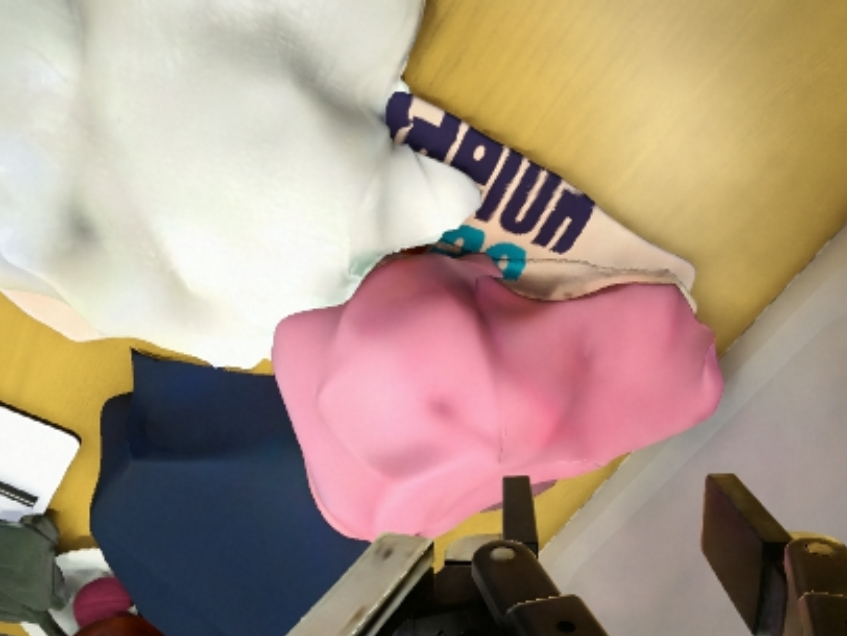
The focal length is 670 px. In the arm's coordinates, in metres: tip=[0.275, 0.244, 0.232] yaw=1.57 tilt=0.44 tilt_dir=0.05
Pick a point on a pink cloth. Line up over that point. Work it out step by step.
Pink cloth: pixel (426, 445)
Spot straight below the gripper: (543, 186)
Offset right in the picture ~ -0.061 m
Offset up in the picture ~ -0.095 m
Picture right, in the arm's axes = (cos(yaw), sin(yaw)) = (cos(1.57), sin(1.57)) = (0.001, 1.000)
Picture up, in the arm's axes = (-sin(yaw), cos(yaw)) = (-1.000, 0.001)
Move = offset right * picture right + offset up * picture up = -0.061 * (0.001, 1.000) + (-0.095) * (-1.000, 0.001) = (0.095, -0.061) m
New position = tip + move = (0.275, 0.244) + (0.095, -0.061) = (0.370, 0.183) m
Distance to move = sqrt(0.095**2 + (-0.061)**2) = 0.113 m
Lined up to begin with (within 0.02 m)? 0.113 >= 0.02, so no
